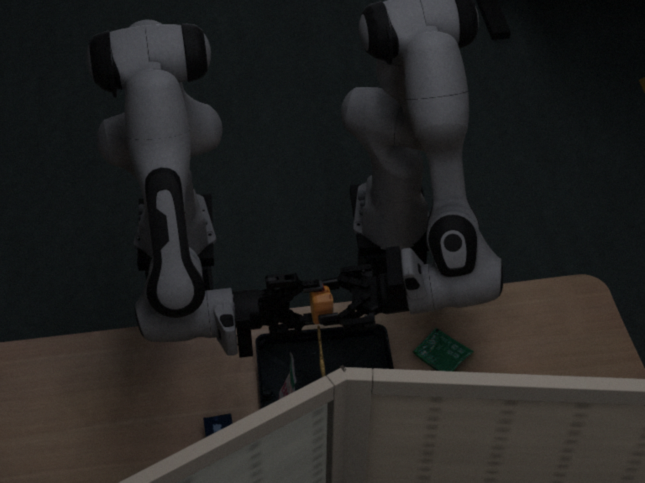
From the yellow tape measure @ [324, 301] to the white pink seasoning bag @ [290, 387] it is 0.22 m.
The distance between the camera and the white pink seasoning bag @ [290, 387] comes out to 2.19 m.
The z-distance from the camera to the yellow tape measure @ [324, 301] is 2.06 m.
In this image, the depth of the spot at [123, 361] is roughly 2.38 m.
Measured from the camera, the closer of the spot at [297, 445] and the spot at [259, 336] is the spot at [297, 445].
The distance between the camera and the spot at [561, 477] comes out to 1.22 m.
